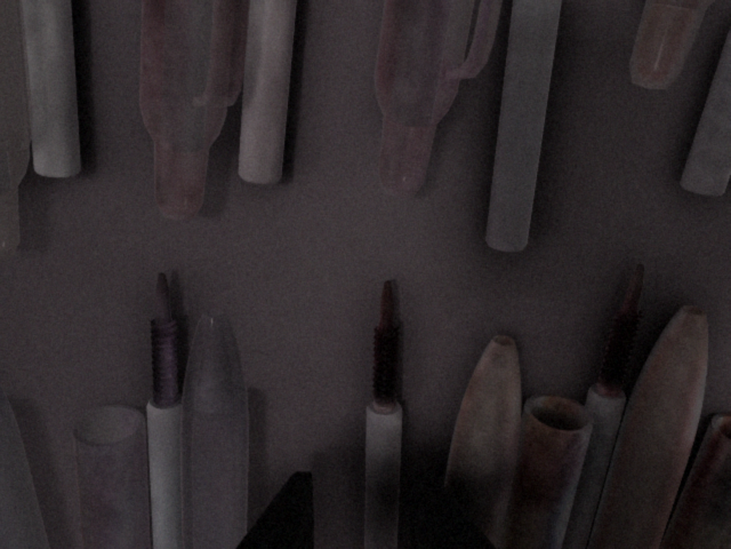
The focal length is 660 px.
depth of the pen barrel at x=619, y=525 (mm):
111
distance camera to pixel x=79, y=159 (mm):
91
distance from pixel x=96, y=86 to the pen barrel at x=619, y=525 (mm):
107
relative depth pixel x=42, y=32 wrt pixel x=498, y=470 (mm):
-22
